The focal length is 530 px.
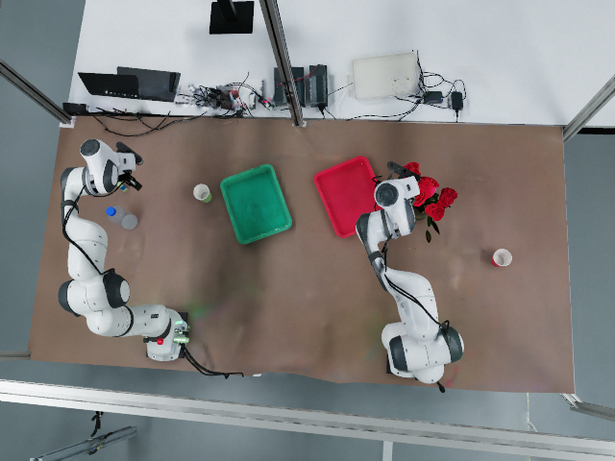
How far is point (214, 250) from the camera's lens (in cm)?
239.3

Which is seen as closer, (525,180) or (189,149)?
(525,180)

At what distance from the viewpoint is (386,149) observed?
2427mm

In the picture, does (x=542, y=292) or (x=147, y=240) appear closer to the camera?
(x=542, y=292)

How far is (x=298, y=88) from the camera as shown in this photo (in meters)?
2.489

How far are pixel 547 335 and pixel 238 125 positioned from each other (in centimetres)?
166.1

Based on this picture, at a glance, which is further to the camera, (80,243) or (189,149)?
(189,149)

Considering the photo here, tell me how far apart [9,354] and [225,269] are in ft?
3.188

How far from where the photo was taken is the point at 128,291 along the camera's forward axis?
66.33 inches

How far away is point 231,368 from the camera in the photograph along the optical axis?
7.439ft

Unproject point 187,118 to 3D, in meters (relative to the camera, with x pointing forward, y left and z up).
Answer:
(2.554, 0.582, 0.544)

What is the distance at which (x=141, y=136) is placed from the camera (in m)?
2.554

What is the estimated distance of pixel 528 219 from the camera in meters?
2.296

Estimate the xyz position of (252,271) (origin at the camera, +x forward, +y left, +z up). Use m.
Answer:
(2.355, 0.248, -0.183)

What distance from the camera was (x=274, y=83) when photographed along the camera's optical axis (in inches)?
99.05

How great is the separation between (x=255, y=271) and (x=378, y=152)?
0.786 metres

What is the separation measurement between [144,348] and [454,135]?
1.691m
